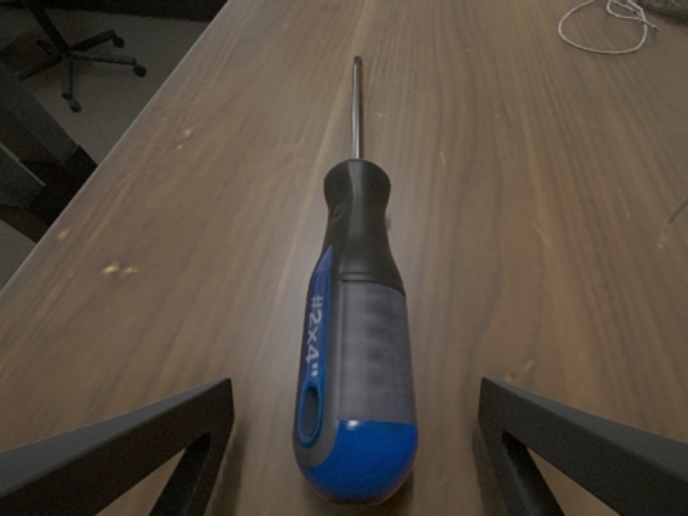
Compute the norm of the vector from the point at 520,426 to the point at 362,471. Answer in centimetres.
The distance is about 3.6 centimetres.
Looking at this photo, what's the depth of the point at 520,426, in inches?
Roughly 2.7 inches from the viewpoint.
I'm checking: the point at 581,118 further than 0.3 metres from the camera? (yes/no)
No.
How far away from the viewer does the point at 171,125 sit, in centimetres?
Estimated at 18.4 centimetres.
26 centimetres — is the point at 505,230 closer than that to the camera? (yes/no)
Yes.
